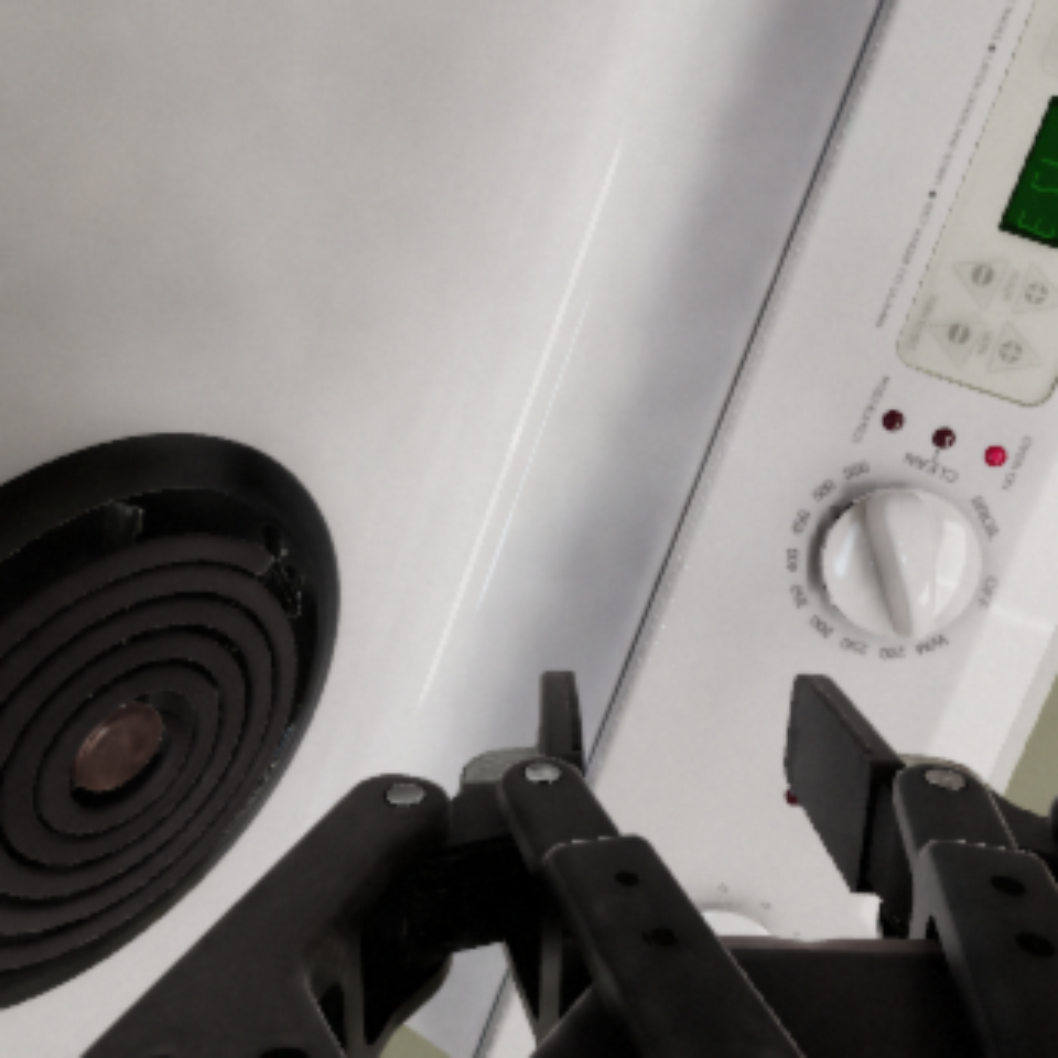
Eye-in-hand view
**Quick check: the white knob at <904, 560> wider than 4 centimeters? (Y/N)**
Y.

